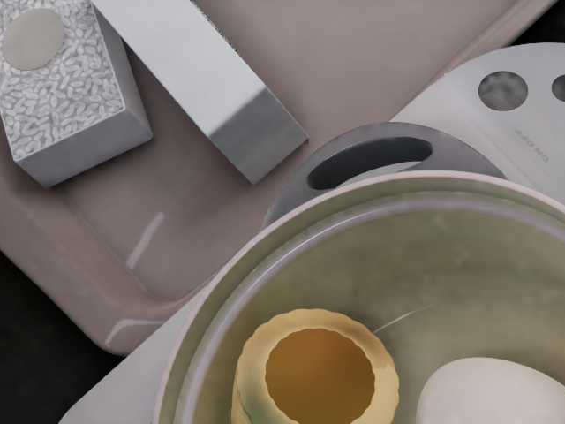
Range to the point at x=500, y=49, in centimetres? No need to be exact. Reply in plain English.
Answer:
The photo places the point at x=500, y=49 at a depth of 52 cm.
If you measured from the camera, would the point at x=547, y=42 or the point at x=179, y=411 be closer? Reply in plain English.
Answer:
Of the point at x=179, y=411 and the point at x=547, y=42, the one nearer the lens is the point at x=179, y=411.
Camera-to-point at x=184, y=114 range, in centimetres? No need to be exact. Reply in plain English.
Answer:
Along the camera's viewing axis, the point at x=184, y=114 is 57 cm out.
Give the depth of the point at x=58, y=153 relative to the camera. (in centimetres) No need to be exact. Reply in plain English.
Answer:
From the lens, the point at x=58, y=153 is about 56 cm away.
